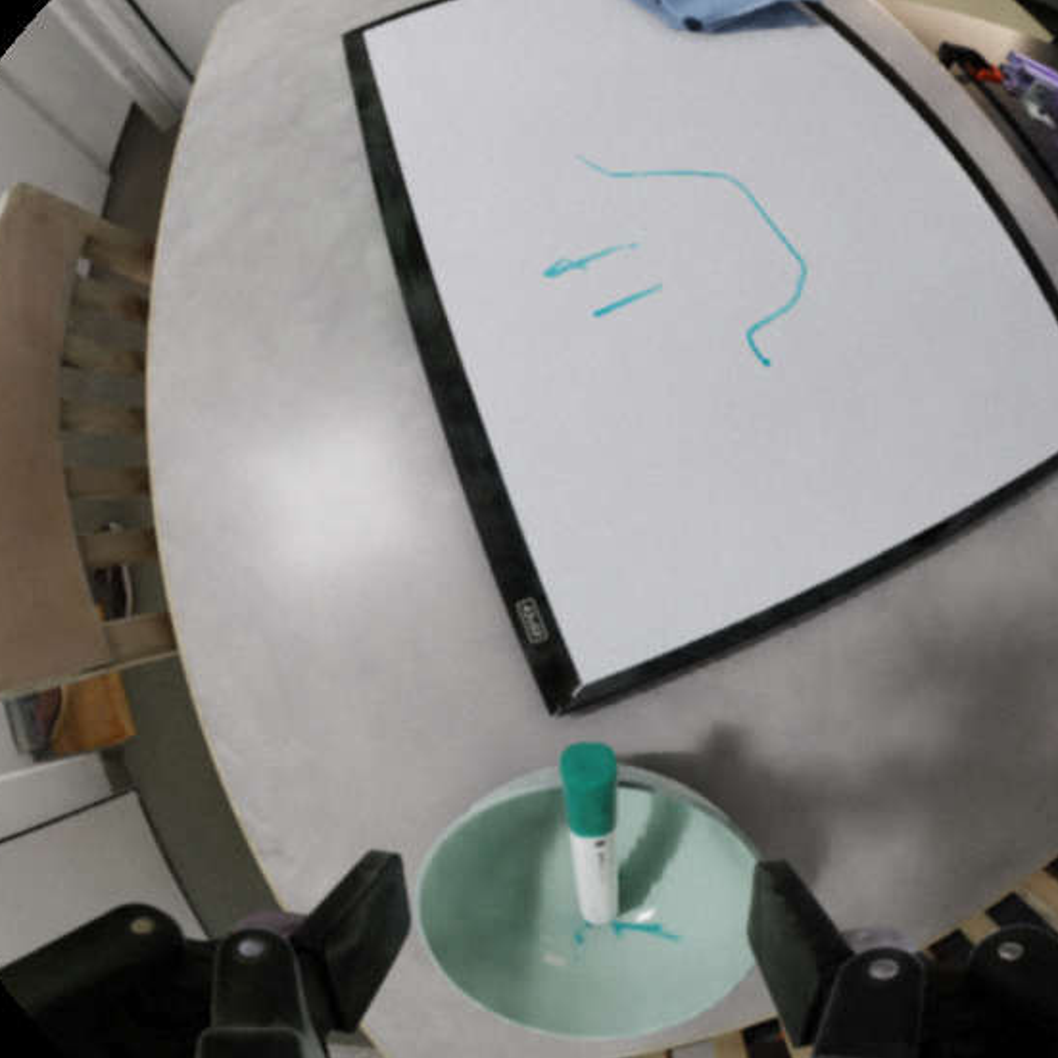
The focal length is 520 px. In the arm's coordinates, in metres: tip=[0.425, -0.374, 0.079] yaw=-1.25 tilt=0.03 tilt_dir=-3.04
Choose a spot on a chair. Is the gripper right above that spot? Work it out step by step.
Chair: at (31, 603)
Spot straight below the gripper: (585, 795)
Error right in the image ≈ -0.338 m
Error up in the image ≈ 0.040 m
Image right, in the arm's axes = (cos(yaw), sin(yaw)) = (cos(-1.25), sin(-1.25)) = (0.315, -0.949)
Image up, in the arm's axes = (-sin(yaw), cos(yaw)) = (0.949, 0.315)
Move = error right × image right + error up × image up = -0.338 × (0.315, -0.949) + 0.040 × (0.949, 0.315) = (-0.069, 0.333) m
Goal = tip + move = (0.425, -0.374) + (-0.069, 0.333) = (0.356, -0.041) m
Length of the move = √((-0.069)² + 0.333²) = 0.340 m
Lined up (within 0.02 m)? 0.340 ≥ 0.02, so no
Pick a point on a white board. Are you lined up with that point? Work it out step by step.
White board: at (626, 269)
Spot straight below the gripper: (585, 795)
Error right in the image ≈ 0.019 m
Error up in the image ≈ 0.228 m
Image right, in the arm's axes = (cos(yaw), sin(yaw)) = (cos(-1.25), sin(-1.25)) = (0.315, -0.949)
Image up, in the arm's axes = (-sin(yaw), cos(yaw)) = (0.949, 0.315)
Move = error right × image right + error up × image up = 0.019 × (0.315, -0.949) + 0.228 × (0.949, 0.315) = (0.222, 0.054) m
Goal = tip + move = (0.425, -0.374) + (0.222, 0.054) = (0.647, -0.320) m
Length of the move = √(0.222² + 0.054²) = 0.228 m
Lined up (within 0.02 m)? 0.228 ≥ 0.02, so no
